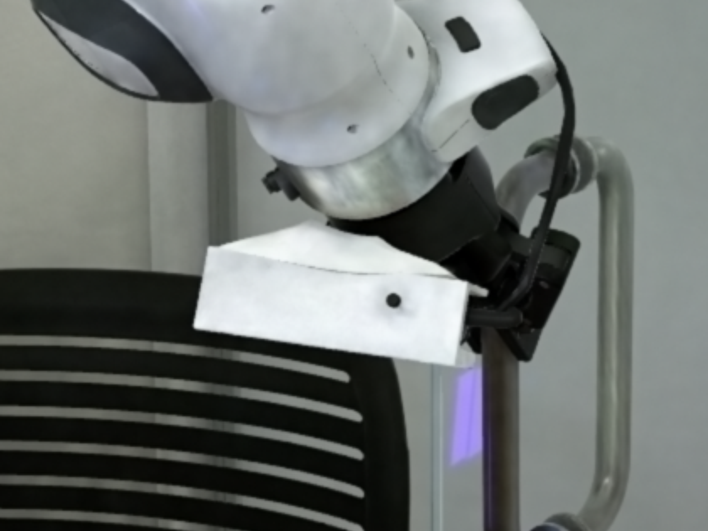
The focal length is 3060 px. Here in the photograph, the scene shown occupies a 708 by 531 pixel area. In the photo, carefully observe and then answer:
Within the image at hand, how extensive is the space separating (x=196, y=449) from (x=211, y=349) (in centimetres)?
26.8

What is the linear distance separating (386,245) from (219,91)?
4.09 inches

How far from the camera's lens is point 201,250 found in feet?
8.161

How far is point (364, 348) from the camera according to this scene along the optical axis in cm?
132.9

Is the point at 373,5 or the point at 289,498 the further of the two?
the point at 289,498

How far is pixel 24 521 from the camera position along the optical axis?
227.9 centimetres

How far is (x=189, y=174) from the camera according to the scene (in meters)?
2.465

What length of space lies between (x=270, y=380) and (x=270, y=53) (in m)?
0.984

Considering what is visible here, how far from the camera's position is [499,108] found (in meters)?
1.344

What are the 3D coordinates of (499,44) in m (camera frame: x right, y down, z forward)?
(0.064, -0.097, 1.344)

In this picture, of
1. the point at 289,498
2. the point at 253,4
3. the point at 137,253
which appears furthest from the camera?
the point at 137,253

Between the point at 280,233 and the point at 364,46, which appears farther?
the point at 280,233

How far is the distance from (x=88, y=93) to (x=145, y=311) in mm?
223

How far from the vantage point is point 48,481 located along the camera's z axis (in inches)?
97.00

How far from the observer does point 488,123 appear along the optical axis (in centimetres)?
134.4

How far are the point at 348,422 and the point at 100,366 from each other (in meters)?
0.213

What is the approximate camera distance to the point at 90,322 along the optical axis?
7.471 feet

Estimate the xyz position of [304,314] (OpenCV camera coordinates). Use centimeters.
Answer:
(-2.2, 2.1, 134.6)

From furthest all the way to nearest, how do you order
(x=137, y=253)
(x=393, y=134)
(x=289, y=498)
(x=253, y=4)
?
(x=137, y=253)
(x=289, y=498)
(x=393, y=134)
(x=253, y=4)

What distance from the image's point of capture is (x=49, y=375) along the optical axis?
244.3 centimetres

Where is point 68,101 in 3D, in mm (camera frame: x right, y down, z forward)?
(-223, -128, 2398)

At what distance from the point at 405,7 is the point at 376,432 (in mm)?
811

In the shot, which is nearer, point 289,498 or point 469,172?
point 469,172
